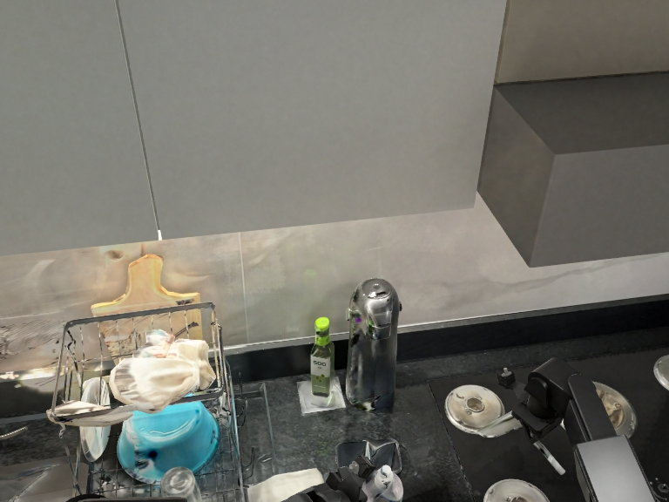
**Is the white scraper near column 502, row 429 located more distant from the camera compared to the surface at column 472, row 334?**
no

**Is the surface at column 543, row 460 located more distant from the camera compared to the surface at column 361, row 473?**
yes

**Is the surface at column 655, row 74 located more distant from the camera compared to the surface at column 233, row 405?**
no

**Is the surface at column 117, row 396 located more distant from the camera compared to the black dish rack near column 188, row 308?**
no

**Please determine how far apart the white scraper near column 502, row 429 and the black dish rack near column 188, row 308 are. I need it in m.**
A straight line from the white scraper near column 502, row 429 to the black dish rack near column 188, row 308 would be 0.67 m long.

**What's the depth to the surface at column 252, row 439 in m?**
Measured from the camera, the surface at column 252, row 439 is 1.53 m away.

